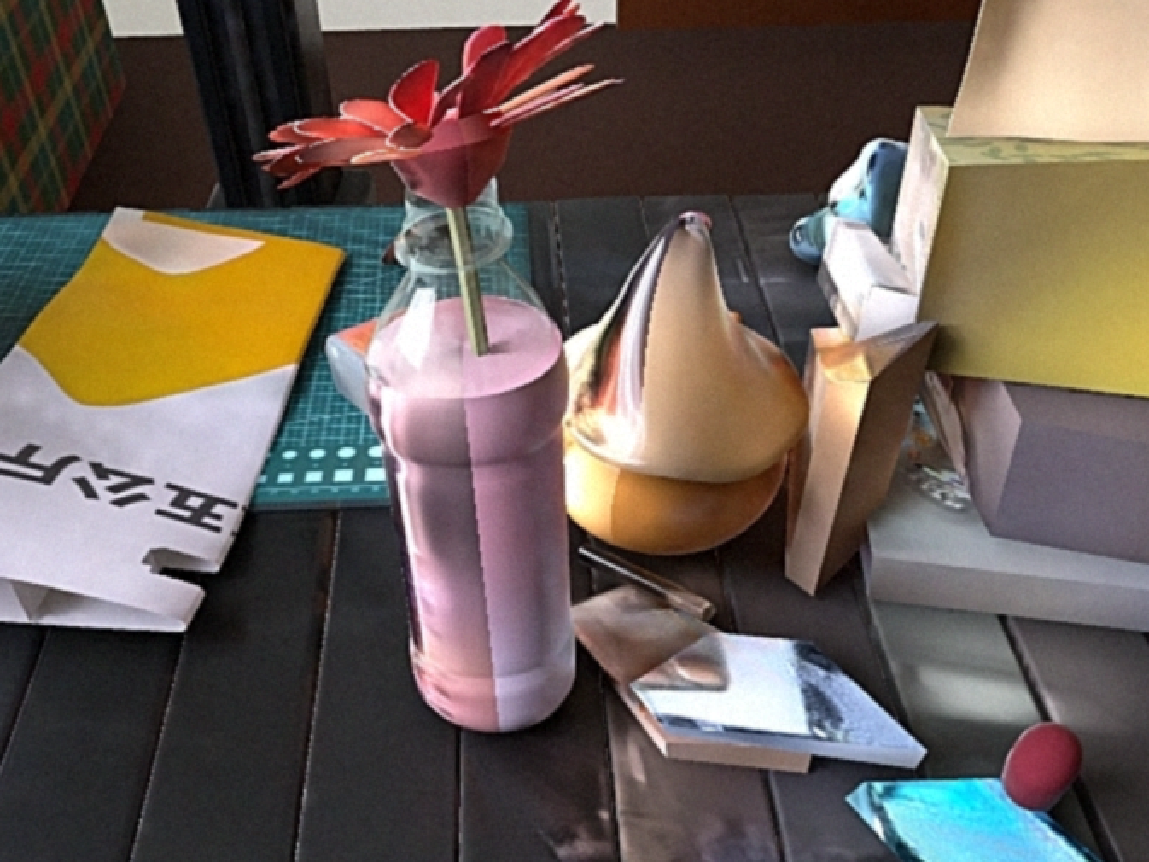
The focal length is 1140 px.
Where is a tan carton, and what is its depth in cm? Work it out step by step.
Position in the image: (845, 473)
Opposite edges: (795, 583), (872, 336)
Size in the image = √((872 − 795)² + (583 − 336)²) = 259 px
True size ≈ 11.0 cm
Distance = focal length × true size / size in the image = 1140 × 11.0 / 259 = 48.4 cm
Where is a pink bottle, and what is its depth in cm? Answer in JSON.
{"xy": [485, 328], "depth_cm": 32.1}
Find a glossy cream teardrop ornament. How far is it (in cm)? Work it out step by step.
Position in the image: (651, 369)
Opposite edges: (620, 293), (727, 481)
Size in the image = √((727 − 620)² + (481 − 293)²) = 216 px
True size ≈ 8.5 cm
Distance = focal length × true size / size in the image = 1140 × 8.5 / 216 = 44.9 cm
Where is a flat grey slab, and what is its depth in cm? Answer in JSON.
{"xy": [931, 543], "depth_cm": 48.2}
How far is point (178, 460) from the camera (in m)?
0.538
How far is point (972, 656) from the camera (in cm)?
47.3
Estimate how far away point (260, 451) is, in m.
0.557
